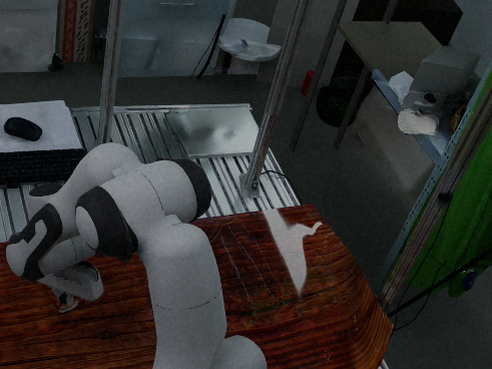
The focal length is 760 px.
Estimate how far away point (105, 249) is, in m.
1.119
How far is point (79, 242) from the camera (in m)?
1.480
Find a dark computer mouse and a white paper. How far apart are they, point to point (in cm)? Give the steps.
Dark computer mouse: pixel (29, 132), depth ≈ 209.8 cm
White paper: pixel (47, 111), depth ≈ 221.5 cm
Gap in the image plane ≈ 8.3 cm
Depth gap = 221.5 - 209.8 = 11.7 cm
Total distance = sqrt(gap in the image plane^2 + depth gap^2) = sqrt(8.3^2 + 11.7^2) = 14.3 cm
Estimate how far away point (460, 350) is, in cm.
298.0
